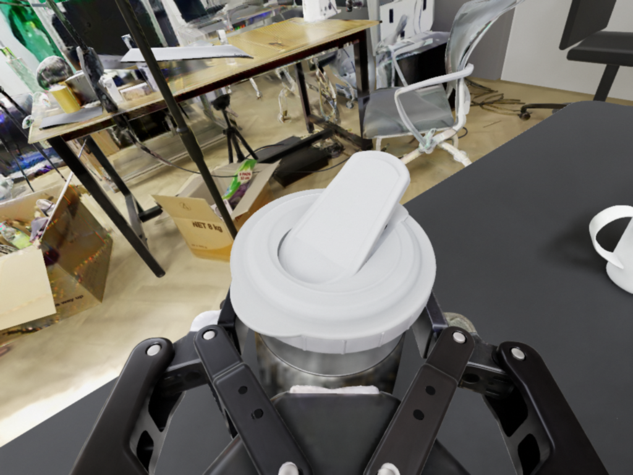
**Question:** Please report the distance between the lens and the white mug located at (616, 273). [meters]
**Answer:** From the viewpoint of this photo, the white mug located at (616, 273) is 0.369m away.

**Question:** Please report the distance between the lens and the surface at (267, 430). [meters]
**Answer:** From the viewpoint of this photo, the surface at (267, 430) is 0.086m away.

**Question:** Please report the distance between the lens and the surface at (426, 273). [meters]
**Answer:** From the viewpoint of this photo, the surface at (426, 273) is 0.123m away.

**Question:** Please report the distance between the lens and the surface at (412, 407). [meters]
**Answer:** From the viewpoint of this photo, the surface at (412, 407) is 0.091m away.

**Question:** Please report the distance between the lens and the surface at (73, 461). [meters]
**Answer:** From the viewpoint of this photo, the surface at (73, 461) is 0.338m away.

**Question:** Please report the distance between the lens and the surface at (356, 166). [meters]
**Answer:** From the viewpoint of this photo, the surface at (356, 166) is 0.138m away.

